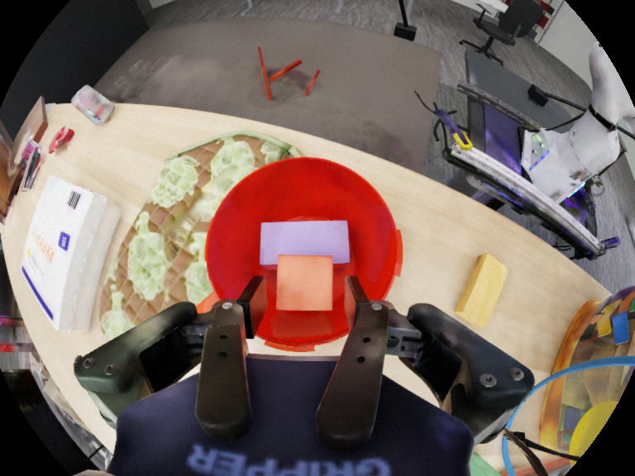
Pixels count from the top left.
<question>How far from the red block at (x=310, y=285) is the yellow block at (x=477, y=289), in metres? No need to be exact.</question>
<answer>0.18 metres</answer>
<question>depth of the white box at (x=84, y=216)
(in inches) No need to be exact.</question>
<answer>8 inches</answer>
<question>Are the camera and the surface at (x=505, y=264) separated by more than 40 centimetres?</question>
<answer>no</answer>
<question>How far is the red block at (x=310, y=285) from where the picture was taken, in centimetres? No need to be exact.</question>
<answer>15 centimetres</answer>
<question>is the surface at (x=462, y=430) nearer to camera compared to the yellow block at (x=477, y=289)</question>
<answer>yes</answer>
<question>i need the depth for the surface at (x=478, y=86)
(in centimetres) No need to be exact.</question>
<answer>49 centimetres</answer>
